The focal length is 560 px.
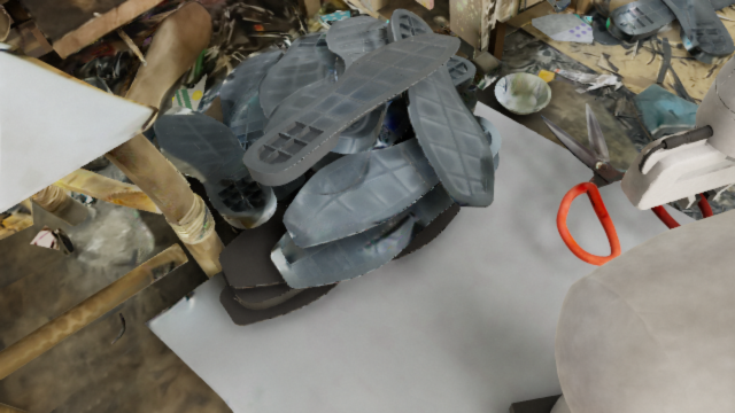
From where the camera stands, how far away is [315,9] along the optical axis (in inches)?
40.37

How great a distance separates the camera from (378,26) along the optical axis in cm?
73.7

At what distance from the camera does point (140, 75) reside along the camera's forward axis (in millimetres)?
894

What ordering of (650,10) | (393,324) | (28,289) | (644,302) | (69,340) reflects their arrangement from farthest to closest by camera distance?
1. (650,10)
2. (28,289)
3. (69,340)
4. (393,324)
5. (644,302)

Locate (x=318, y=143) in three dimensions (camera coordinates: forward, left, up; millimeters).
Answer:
(485, 42, 54)

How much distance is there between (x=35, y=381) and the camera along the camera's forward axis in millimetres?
685

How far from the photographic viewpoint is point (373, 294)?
65.4 centimetres

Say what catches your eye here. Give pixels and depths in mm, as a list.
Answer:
- grey shoe sole (325, 211): 571 mm
- brown sole template (185, 24): 971 mm
- red handled shears (598, 180): 652 mm
- purple dotted scrap (561, 22): 960 mm
- grey rubber sole (275, 165): 474 mm

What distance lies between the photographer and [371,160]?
1.965ft

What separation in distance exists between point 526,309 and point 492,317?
0.04 meters

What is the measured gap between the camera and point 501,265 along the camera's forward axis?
2.170 feet

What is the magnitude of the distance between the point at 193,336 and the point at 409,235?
0.893ft

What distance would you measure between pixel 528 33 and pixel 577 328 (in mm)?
828

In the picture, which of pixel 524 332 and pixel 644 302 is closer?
pixel 644 302

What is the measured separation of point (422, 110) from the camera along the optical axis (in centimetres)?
60.6

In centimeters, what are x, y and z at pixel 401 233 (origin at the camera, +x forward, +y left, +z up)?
(60.8, -3.7, -2.9)

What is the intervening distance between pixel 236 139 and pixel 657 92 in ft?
2.04

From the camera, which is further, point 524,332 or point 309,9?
point 309,9
